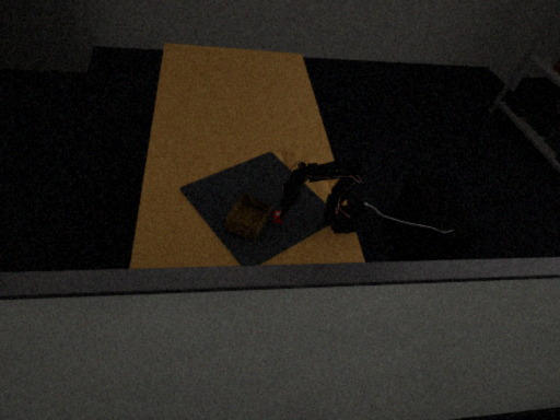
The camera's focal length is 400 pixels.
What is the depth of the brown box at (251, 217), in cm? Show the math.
Real size ≈ 11.3 cm
Endpoints: (232, 209), (264, 224)
Apparent size = sqrt((264 - 232)^2 + (224 - 209)^2) = 35 px
Depth = focal length * real size / apparent size = 400 * 11.3 / 35 = 129.1 cm
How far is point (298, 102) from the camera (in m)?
1.784
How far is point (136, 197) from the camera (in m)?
2.246
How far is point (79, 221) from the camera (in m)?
2.081
